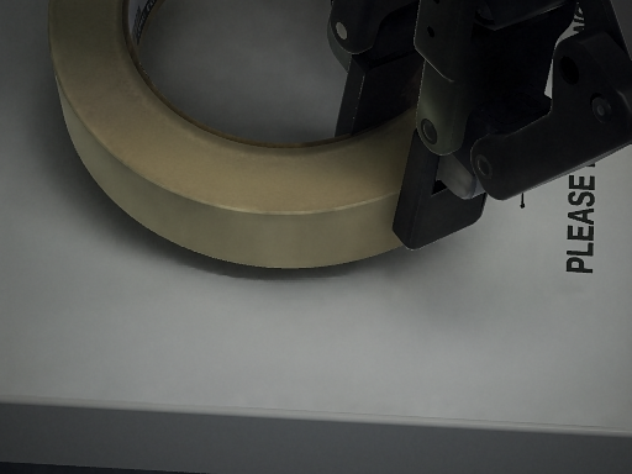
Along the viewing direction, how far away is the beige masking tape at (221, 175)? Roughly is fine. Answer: 51 centimetres
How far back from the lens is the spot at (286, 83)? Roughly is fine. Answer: 56 centimetres
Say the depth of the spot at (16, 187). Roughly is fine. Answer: 55 centimetres
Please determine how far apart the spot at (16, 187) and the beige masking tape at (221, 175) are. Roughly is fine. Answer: 6 centimetres
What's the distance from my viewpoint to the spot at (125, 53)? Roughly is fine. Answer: 53 centimetres
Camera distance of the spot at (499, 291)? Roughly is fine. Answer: 53 centimetres
